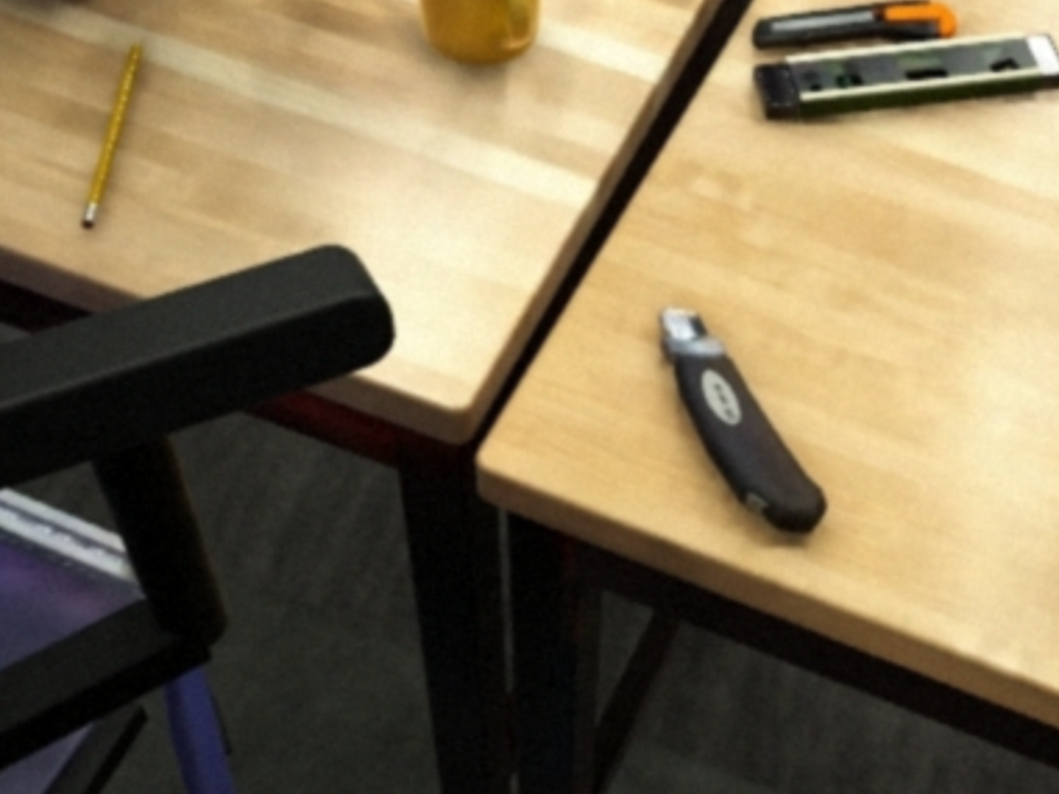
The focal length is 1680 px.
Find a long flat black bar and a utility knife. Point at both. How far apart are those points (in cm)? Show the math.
Long flat black bar: at (809, 79), depth: about 115.6 cm
Utility knife: at (767, 37), depth: about 118.6 cm
Gap in the image plane: about 4.6 cm
Depth gap = 118.6 - 115.6 = 3.0 cm
Straight-line distance = sqrt(gap in the image plane^2 + depth gap^2) = sqrt(4.6^2 + 3.0^2) = 5.5 cm
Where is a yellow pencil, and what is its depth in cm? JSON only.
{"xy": [93, 213], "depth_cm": 104.4}
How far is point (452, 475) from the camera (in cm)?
107.7
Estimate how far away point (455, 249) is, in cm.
106.4
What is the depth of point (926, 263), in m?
1.094
